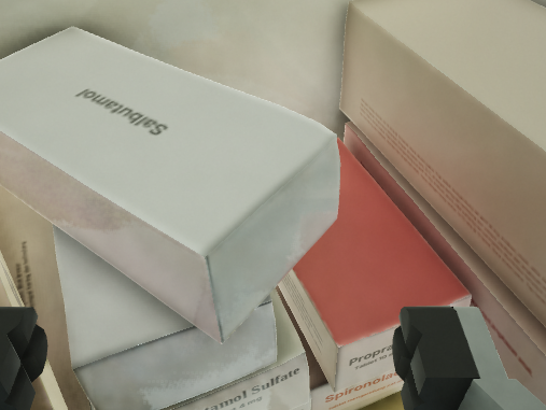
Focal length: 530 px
how far away is the spot at pixel (x=490, y=383) from the camera in this shot
(Unit: inches) About 3.7 in.
how far away is the spot at pixel (x=178, y=116) from the camera in this shot
(Unit: inches) About 6.1 in.
how far away is the spot at pixel (x=37, y=361) from the camera in this shot
(Unit: inches) About 4.3 in.
how far away is the spot at pixel (x=471, y=310) from the camera in this shot
(Unit: inches) About 4.2 in.
how far away is the spot at pixel (x=419, y=131) from the camera in this shot
(Unit: inches) About 8.5 in.
how far away is the spot at pixel (x=377, y=401) from the camera in this shot
(Unit: inches) About 9.8 in.
What distance is the spot at pixel (x=357, y=336) from the camera at? (Unit: inches) About 7.6 in.
